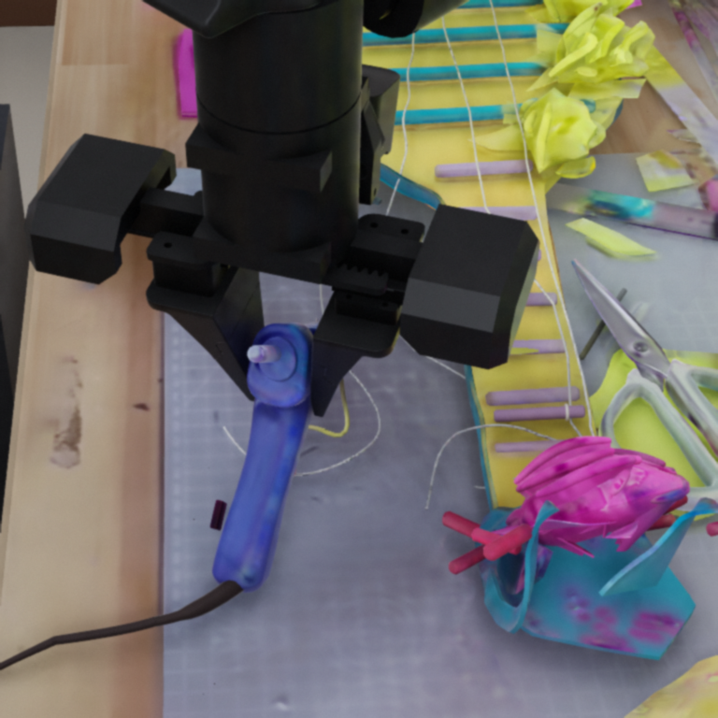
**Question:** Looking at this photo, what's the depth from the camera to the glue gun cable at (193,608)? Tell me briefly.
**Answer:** Maybe 61.0 centimeters.

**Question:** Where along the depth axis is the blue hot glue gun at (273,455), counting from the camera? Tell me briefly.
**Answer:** It's roughly 62.5 centimeters from the lens.

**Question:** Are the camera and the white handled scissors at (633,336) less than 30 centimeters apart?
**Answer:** No.

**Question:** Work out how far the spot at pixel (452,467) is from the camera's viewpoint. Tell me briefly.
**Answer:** The spot at pixel (452,467) sits about 70.4 centimeters away.

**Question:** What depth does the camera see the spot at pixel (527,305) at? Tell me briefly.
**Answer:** About 74.9 centimeters from the camera.

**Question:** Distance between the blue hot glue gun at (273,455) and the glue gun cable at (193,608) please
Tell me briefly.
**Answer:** Estimated: 6.8 centimeters.

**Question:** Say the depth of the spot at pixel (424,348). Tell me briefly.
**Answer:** About 56.1 centimeters from the camera.

